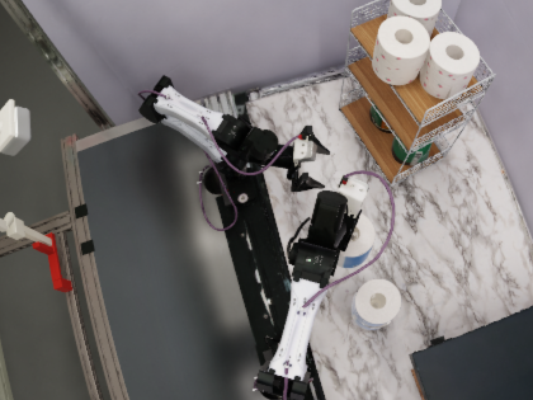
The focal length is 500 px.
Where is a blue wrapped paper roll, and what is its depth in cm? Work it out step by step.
Position in the image: (364, 309)
Endpoints: (359, 320), (394, 284)
Apparent span = √((394 − 359)² + (320 − 284)²) = 50 px
Physical span ≈ 12.0 cm
Depth = focal length × physical span / apparent span = 500 × 12.0 / 50 = 120.0 cm
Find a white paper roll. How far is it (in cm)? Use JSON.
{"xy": [454, 51], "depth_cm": 101.7}
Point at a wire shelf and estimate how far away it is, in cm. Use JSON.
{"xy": [414, 107], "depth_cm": 107.8}
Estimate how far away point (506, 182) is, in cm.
150.5
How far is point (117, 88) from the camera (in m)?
1.326
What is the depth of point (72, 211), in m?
1.438
